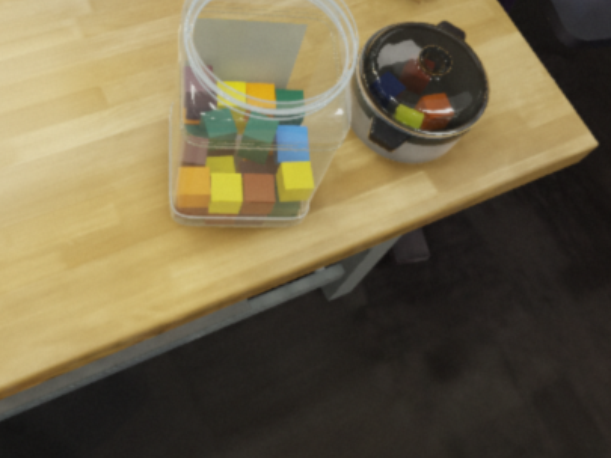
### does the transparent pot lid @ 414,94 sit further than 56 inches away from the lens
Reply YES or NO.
NO

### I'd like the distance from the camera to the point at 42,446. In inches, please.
roughly 47.0 inches

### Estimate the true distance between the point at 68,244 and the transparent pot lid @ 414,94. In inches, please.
roughly 12.6 inches

